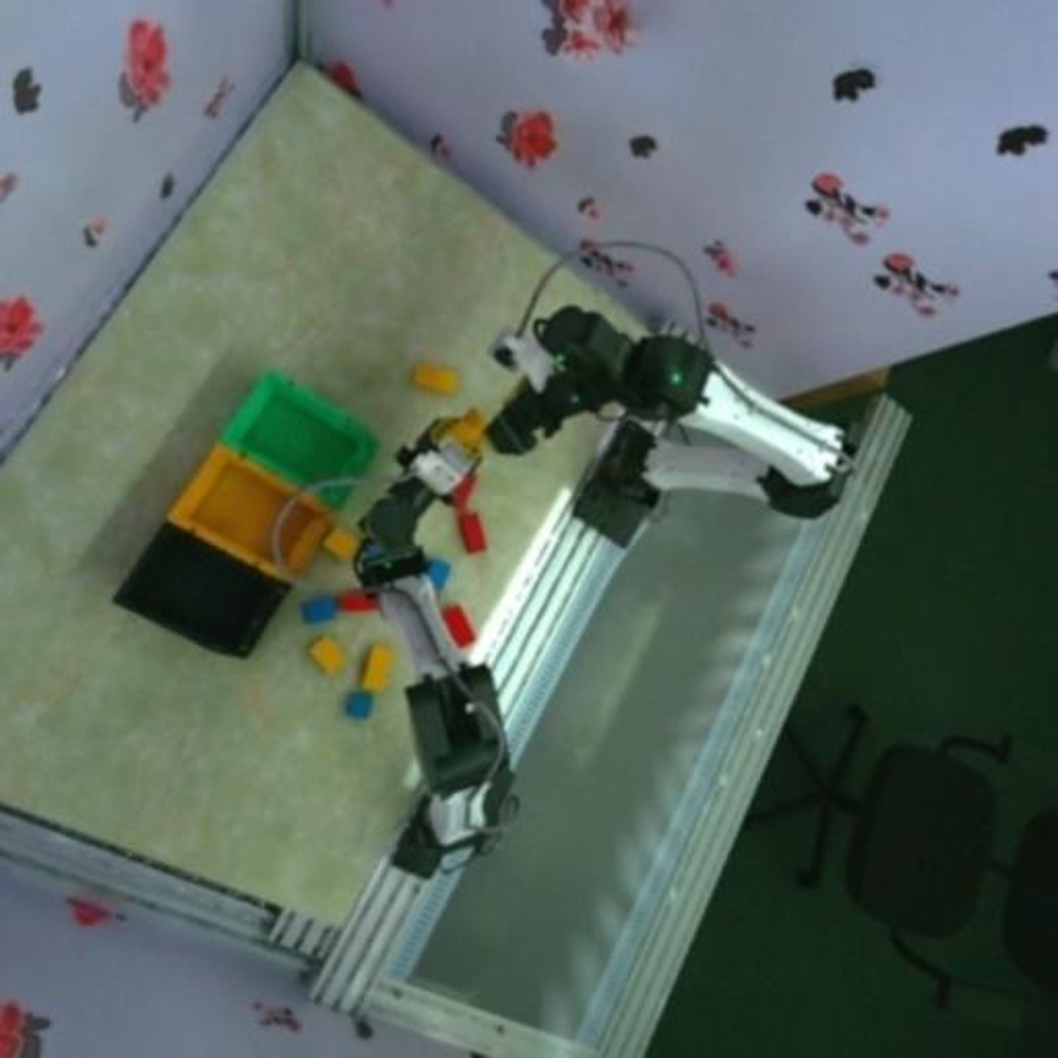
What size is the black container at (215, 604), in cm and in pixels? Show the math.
Actual span ≈ 18.2 cm
Edge pixels: (138, 560), (266, 627)
Span in pixels = √((266 − 138)² + (627 − 560)²) = 144 px
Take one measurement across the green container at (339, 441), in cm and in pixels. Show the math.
Actual span ≈ 18.3 cm
Edge pixels: (244, 404), (361, 474)
Span in pixels = √((361 − 244)² + (474 − 404)²) = 136 px
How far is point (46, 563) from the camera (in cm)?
84.3
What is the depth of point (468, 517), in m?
1.01
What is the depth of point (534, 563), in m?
1.07
